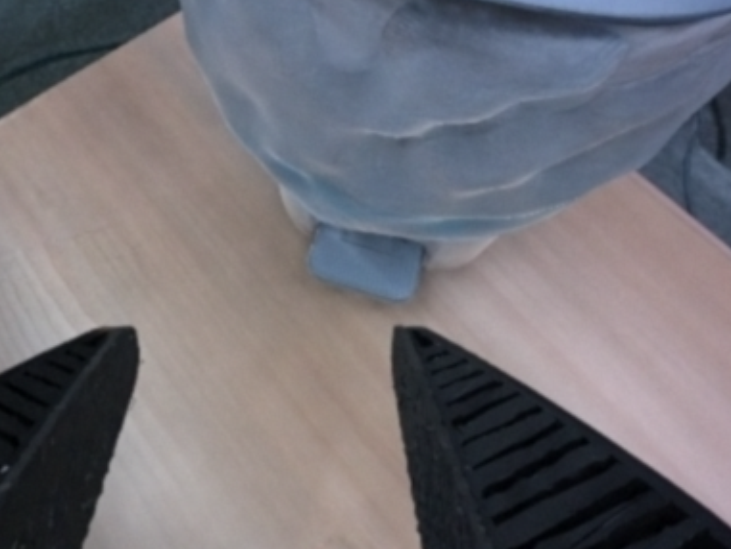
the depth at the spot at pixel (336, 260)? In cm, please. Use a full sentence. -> Along the camera's viewing axis, the spot at pixel (336, 260) is 31.9 centimeters out.
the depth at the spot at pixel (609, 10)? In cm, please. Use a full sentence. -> Along the camera's viewing axis, the spot at pixel (609, 10) is 11.6 centimeters out.
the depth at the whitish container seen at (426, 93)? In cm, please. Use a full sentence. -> Along the camera's viewing axis, the whitish container seen at (426, 93) is 14.3 centimeters out.
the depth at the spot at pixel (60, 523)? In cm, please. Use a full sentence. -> Along the camera's viewing axis, the spot at pixel (60, 523) is 6.6 centimeters out.
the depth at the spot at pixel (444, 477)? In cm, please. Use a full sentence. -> Along the camera's viewing axis, the spot at pixel (444, 477) is 6.5 centimeters out.
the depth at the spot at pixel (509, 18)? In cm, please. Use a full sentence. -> Along the camera's viewing axis, the spot at pixel (509, 18) is 12.5 centimeters out.
